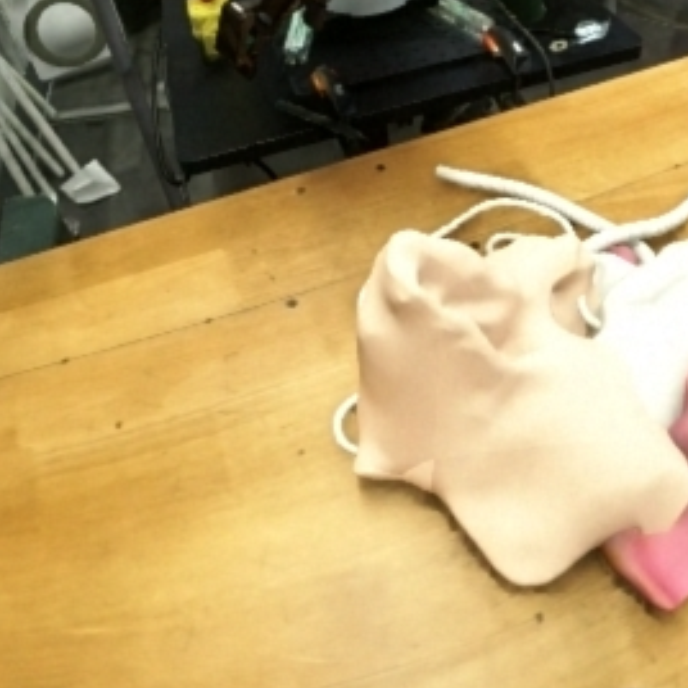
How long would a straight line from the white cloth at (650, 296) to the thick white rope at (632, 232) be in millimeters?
109
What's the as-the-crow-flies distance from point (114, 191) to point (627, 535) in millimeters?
1880
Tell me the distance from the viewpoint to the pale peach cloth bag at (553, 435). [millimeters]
386
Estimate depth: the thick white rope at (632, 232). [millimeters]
522
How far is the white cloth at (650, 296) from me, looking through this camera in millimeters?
432
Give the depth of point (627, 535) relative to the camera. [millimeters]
392
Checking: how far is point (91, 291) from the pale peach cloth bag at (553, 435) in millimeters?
414
